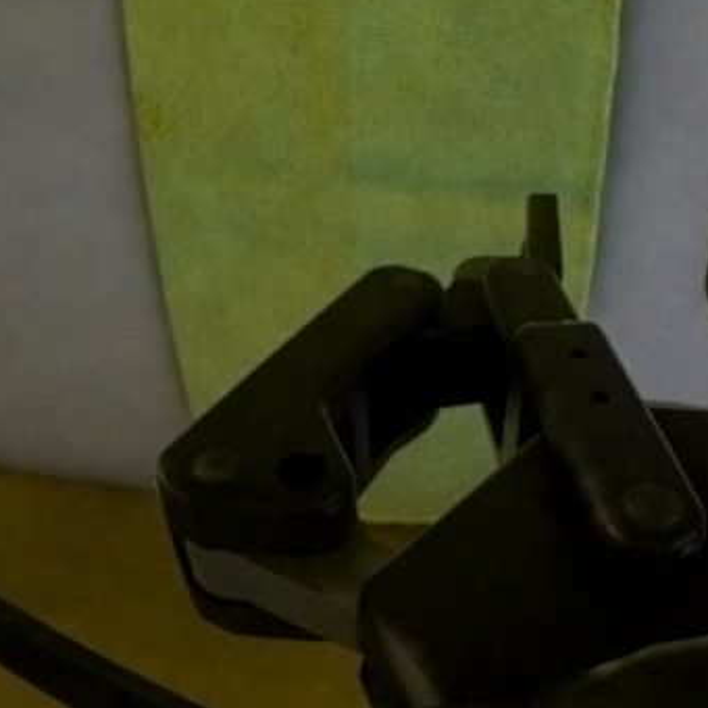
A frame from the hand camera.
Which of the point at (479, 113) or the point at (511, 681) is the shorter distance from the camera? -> The point at (511, 681) is nearer.
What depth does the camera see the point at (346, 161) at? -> Roughly 23.9 centimetres from the viewpoint.
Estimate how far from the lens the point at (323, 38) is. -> Maybe 21.7 centimetres.
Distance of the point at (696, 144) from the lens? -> It's roughly 22.5 centimetres from the lens.
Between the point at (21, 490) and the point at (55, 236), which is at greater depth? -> The point at (21, 490), it's more distant.
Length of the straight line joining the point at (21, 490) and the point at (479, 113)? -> It comes to 29.6 centimetres.
